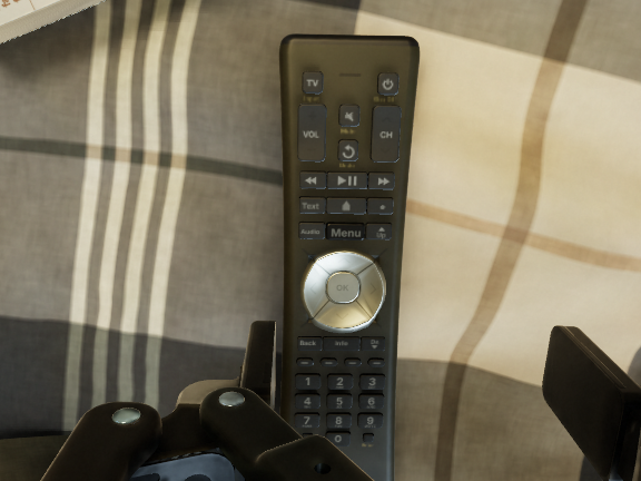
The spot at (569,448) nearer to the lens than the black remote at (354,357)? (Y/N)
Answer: N
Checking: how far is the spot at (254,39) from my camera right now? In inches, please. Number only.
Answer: 9.4
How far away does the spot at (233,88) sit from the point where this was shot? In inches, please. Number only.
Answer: 9.4
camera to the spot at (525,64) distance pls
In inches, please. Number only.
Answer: 9.3
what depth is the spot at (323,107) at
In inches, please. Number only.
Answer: 8.5
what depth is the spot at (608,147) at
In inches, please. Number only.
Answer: 9.6
